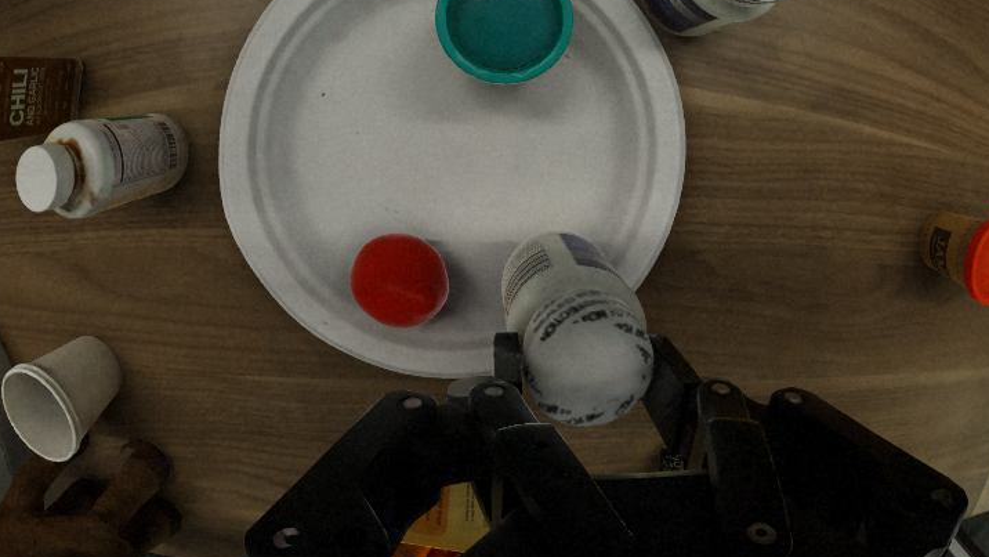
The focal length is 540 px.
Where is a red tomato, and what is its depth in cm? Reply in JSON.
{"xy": [419, 288], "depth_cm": 22.6}
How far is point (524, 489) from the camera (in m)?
0.087
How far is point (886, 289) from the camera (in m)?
0.279
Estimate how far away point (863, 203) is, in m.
0.261
